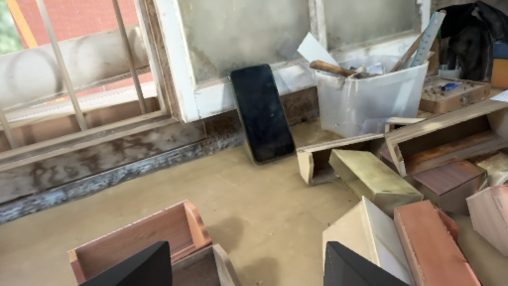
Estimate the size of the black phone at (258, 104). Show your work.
Physical span ≈ 16.6 cm
Endpoints: (246, 66), (276, 160)
Apparent span = √((276 - 246)² + (160 - 66)²) = 99 px
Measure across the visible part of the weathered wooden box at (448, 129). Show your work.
Physical span ≈ 6.2 cm
Endpoints: (443, 112), (458, 161)
Apparent span = √((458 - 443)² + (161 - 112)²) = 51 px
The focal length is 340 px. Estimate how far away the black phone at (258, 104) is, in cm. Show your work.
Depth = focal length · physical span / apparent span = 340 · 16.6 / 99 = 57.0 cm
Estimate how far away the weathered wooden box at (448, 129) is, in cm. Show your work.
Depth = focal length · physical span / apparent span = 340 · 6.2 / 51 = 41.3 cm
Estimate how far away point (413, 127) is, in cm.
40.4
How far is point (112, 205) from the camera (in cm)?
50.1
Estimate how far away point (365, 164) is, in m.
0.420
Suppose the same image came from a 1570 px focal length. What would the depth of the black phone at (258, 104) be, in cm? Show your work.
Depth = focal length · physical span / apparent span = 1570 · 16.6 / 99 = 263.3 cm
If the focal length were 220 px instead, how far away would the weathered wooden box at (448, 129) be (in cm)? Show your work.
Depth = focal length · physical span / apparent span = 220 · 6.2 / 51 = 26.7 cm
